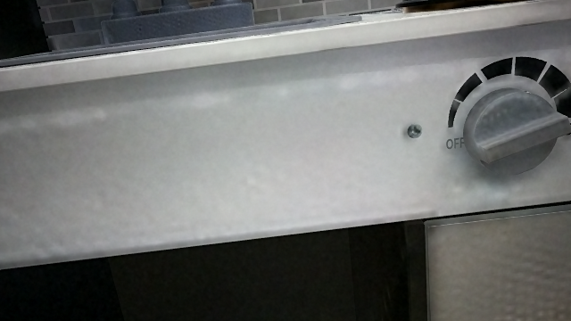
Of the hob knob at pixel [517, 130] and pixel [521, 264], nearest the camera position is the hob knob at pixel [517, 130].
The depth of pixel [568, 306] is 0.259 m.
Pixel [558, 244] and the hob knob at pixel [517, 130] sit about 0.084 m from each other.
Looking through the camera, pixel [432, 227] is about 0.245 m away.
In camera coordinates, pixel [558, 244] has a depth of 0.248 m.
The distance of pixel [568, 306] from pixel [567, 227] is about 0.049 m.
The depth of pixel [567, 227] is 0.245 m.
